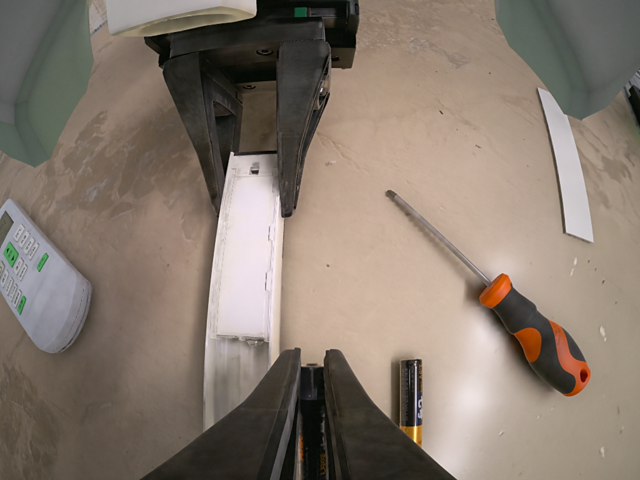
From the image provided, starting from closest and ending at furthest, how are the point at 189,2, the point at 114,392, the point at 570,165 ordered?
the point at 189,2 < the point at 114,392 < the point at 570,165

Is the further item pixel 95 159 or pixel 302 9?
pixel 95 159

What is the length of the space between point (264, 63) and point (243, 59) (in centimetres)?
2.4

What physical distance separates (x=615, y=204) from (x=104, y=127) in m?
0.42

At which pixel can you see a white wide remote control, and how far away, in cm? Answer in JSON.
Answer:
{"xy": [54, 299], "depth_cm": 12.3}

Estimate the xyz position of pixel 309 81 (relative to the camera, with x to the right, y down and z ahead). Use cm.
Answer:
(-0.4, -6.4, 11.3)

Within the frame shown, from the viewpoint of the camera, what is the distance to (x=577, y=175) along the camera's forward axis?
168mm

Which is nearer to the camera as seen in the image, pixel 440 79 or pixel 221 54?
pixel 221 54

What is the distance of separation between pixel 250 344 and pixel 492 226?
0.14 m

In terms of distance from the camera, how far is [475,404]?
0.12 m

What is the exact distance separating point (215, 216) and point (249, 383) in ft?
0.29

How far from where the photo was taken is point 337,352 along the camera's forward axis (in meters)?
0.09

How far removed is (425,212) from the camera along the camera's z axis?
16.0 centimetres

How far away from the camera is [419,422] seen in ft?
0.37

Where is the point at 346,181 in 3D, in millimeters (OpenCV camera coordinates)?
(15, -32, 168)

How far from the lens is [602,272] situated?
5.66 inches

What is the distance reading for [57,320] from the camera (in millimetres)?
119

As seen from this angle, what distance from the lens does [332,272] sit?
149 mm
